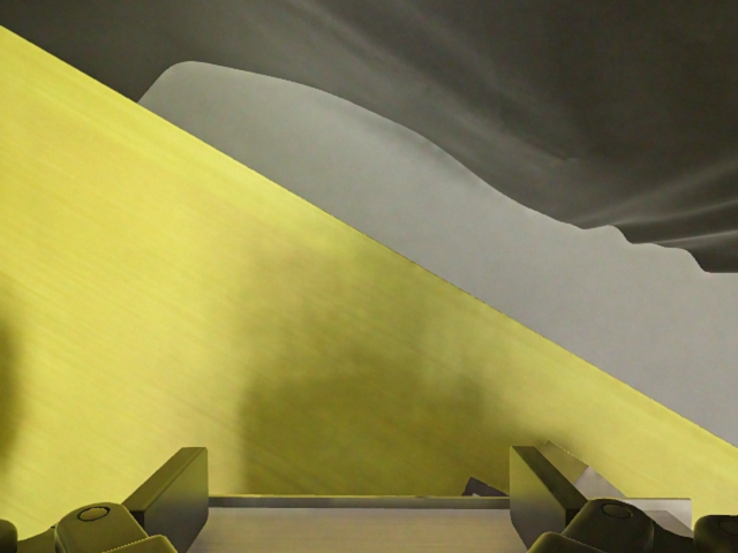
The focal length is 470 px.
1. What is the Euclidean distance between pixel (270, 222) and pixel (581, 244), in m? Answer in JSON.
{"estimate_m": 0.883}
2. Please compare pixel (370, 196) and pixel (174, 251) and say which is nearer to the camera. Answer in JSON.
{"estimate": "pixel (174, 251)"}
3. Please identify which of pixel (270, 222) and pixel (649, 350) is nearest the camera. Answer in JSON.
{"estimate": "pixel (270, 222)"}
